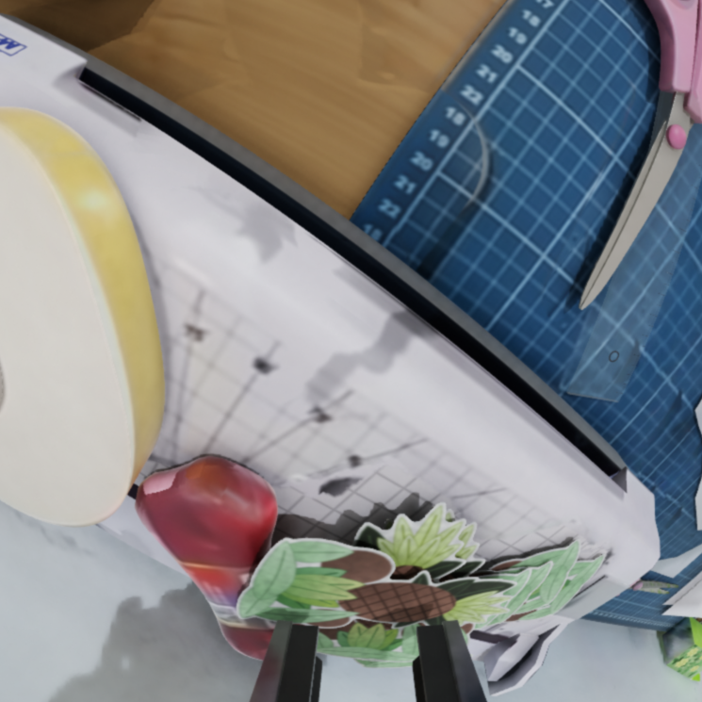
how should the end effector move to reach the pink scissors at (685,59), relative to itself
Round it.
Right by 5 inches, then up by 8 inches, then forward by 1 inch.
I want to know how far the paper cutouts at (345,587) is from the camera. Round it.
4 inches.
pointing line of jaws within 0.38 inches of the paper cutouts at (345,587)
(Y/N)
N.
